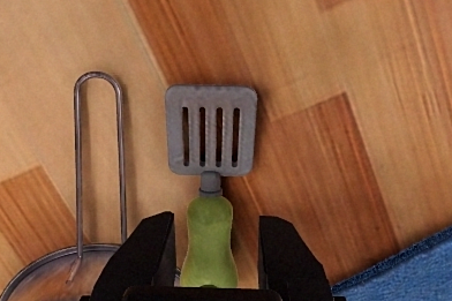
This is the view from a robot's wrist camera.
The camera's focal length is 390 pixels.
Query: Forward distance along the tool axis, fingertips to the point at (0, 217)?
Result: 2.1 centimeters
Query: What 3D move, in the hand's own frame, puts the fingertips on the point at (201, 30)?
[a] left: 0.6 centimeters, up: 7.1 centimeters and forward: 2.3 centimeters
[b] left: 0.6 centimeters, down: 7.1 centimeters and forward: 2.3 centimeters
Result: a
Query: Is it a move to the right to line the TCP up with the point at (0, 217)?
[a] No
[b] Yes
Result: a
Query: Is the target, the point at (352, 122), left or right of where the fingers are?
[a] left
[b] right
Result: b
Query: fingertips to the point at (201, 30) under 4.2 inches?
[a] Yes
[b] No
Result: a
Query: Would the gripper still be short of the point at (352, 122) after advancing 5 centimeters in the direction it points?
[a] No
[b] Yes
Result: a
